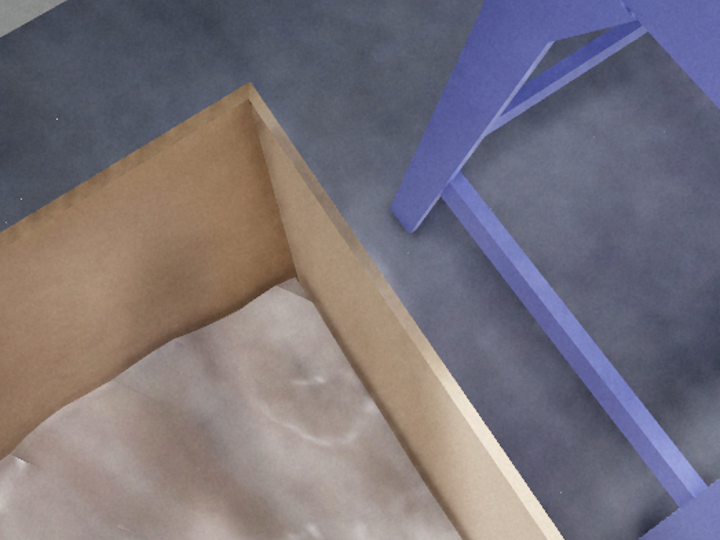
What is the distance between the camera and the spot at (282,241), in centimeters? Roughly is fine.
46 cm
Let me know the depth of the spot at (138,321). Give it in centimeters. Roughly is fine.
43 cm
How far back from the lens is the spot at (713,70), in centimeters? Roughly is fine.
37 cm
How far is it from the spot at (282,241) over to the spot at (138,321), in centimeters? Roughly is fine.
8 cm
